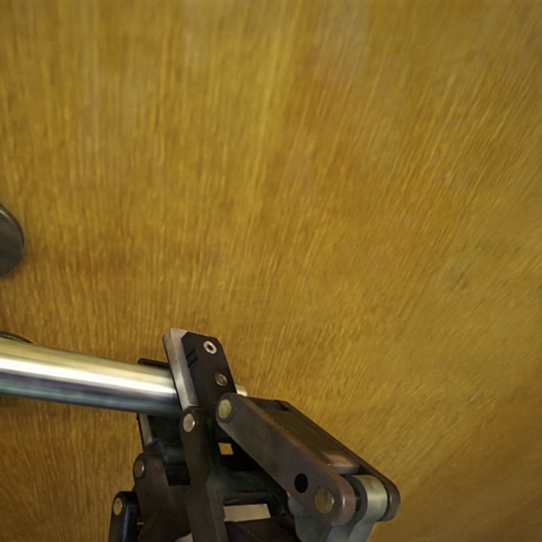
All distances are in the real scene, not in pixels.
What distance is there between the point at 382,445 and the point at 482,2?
1.163ft

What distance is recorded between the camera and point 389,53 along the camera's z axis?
175 mm

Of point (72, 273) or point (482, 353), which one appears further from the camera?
point (482, 353)

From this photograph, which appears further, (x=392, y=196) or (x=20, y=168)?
(x=392, y=196)

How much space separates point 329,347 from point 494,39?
18.0cm

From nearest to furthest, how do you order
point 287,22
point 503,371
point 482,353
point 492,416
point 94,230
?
point 287,22, point 94,230, point 482,353, point 503,371, point 492,416

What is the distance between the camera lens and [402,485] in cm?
53.0

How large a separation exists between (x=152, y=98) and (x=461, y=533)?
78.5 centimetres

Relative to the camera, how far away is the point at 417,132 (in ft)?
0.661

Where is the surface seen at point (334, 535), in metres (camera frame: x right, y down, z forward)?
(0.017, 0.071, 0.142)

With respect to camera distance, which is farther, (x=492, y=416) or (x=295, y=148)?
(x=492, y=416)

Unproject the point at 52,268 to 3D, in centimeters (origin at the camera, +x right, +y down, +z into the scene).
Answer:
(-8.9, -0.1, 21.6)

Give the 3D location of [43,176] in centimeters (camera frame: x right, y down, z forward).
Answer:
(-7.8, -3.2, 18.3)

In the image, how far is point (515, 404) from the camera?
42.8 centimetres

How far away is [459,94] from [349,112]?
0.041 meters

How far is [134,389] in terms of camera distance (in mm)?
191

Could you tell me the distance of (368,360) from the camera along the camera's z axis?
326mm

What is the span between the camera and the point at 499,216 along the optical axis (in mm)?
248

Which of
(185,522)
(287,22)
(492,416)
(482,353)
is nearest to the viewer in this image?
(287,22)

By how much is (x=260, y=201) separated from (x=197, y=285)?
0.054 m

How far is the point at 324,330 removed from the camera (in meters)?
0.291

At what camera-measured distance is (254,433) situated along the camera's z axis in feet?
0.524

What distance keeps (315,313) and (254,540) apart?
0.458 ft
